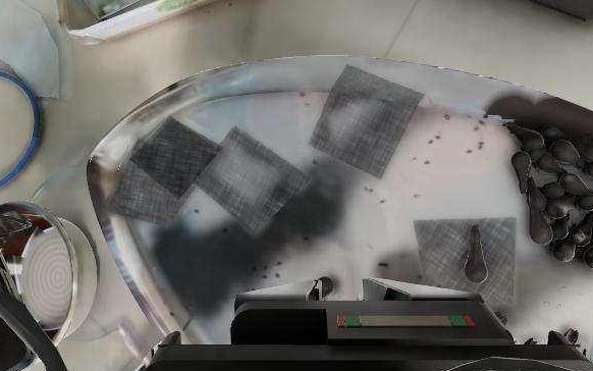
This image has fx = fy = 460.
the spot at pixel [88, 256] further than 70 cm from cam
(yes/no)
no
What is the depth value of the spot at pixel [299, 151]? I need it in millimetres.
293 mm
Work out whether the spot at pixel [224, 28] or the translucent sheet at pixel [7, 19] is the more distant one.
the translucent sheet at pixel [7, 19]
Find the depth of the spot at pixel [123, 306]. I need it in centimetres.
52.4 cm
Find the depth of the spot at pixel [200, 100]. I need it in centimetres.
32.2 cm
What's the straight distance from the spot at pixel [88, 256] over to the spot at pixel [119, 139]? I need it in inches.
9.1 in
